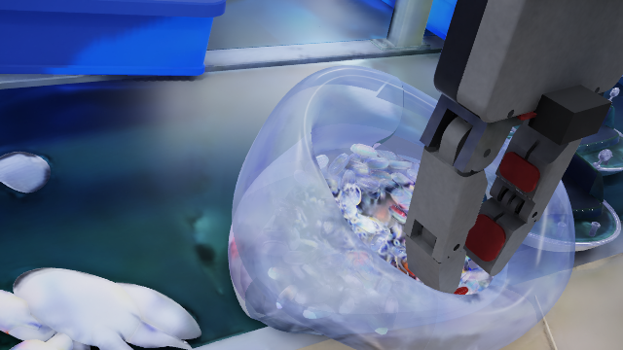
Depth reading at the white gloves near <129, 313>?
1: 31.9 centimetres 2: 22.2 centimetres 3: 45.8 centimetres 4: 65.8 centimetres
Answer: 3
How far off is point <165, 153> from point <8, 346>?
1: 26.4 centimetres 2: 38.2 centimetres
Answer: 1
What distance is point <165, 153> from the camera at?
1: 43.5 centimetres 2: 66.0 centimetres
Answer: 2
distance from camera to point <107, 323>?
1: 74.5 centimetres 2: 44.5 centimetres
Answer: 2
quick check: point <481, 87> or point <169, 323> closer to cam?
1: point <169, 323> 2: point <481, 87>
Answer: 2
how far away is point <481, 87> from point <107, 323>
1: 12.9 centimetres 2: 28.2 centimetres 3: 61.7 centimetres
Answer: 2
